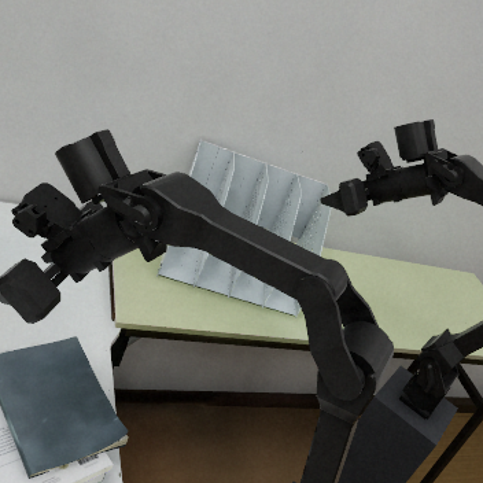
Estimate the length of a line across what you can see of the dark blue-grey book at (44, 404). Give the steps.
Actual span ≈ 14.7 cm
Edge pixels: (5, 420), (99, 384)
Span in the image = √((99 − 5)² + (420 − 384)²) = 101 px
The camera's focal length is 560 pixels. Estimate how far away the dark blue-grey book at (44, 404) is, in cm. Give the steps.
Depth = focal length × actual span ÷ span in the image = 560 × 14.7 ÷ 101 = 81.5 cm
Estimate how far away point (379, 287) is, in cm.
158.1
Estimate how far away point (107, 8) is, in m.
1.125
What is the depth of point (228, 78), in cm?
127.9
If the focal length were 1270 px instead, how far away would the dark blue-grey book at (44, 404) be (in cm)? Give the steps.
Depth = focal length × actual span ÷ span in the image = 1270 × 14.7 ÷ 101 = 184.8 cm
